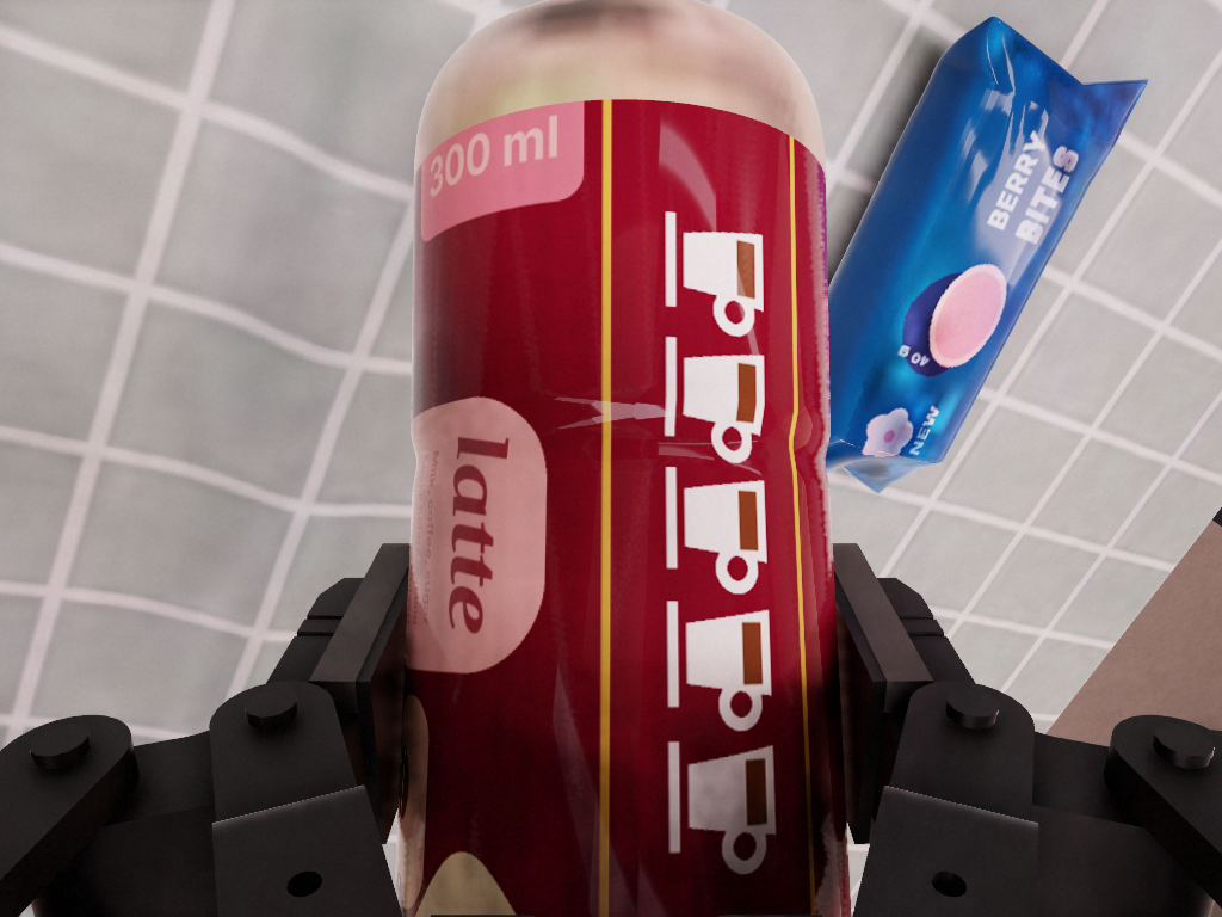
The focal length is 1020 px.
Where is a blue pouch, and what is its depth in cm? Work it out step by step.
Location: (991, 147)
Edge pixels: (830, 472), (1050, 57)
Apparent size = sqrt((1050 - 830)^2 + (472 - 57)^2) = 470 px
Real size ≈ 10.3 cm
Distance from the camera = focal length * real size / apparent size = 1020 * 10.3 / 470 = 22.4 cm
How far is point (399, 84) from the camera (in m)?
0.194
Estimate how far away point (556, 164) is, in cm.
11.2
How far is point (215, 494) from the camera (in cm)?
22.7
